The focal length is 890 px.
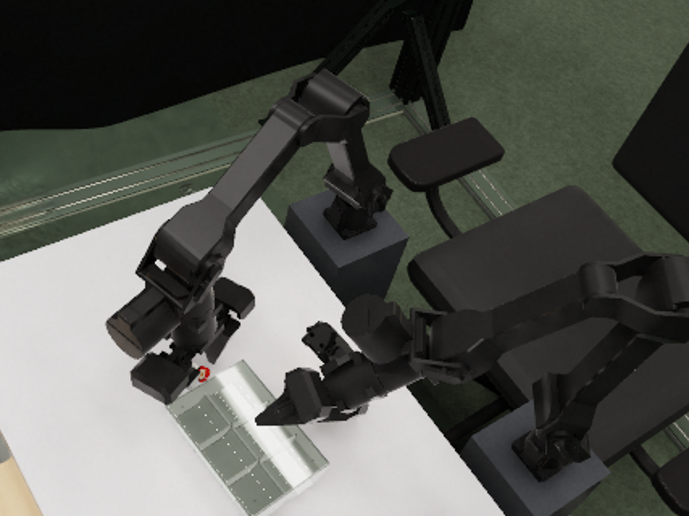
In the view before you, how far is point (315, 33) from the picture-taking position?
8.150ft

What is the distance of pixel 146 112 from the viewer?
90.44 inches

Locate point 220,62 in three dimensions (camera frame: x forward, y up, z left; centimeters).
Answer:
(233.4, 51.4, 32.6)

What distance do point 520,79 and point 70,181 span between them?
1375 mm

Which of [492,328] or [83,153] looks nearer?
[492,328]

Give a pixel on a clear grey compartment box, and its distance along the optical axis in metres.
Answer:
(284, 455), 1.086 metres

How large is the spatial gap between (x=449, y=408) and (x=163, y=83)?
1078mm

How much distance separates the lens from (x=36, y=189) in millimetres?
2095

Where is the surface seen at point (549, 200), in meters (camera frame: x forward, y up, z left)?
(1.798, 0.115, -0.410)

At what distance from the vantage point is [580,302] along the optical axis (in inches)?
36.50

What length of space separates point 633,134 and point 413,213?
2.264 feet

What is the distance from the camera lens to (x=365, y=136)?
2432 millimetres

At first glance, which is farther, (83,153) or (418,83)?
(418,83)

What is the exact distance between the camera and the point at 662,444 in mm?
2030

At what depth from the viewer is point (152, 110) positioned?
230.7cm

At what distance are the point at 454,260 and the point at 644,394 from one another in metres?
0.403

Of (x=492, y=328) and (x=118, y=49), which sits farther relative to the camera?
(x=118, y=49)

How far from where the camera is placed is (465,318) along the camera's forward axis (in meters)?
1.020
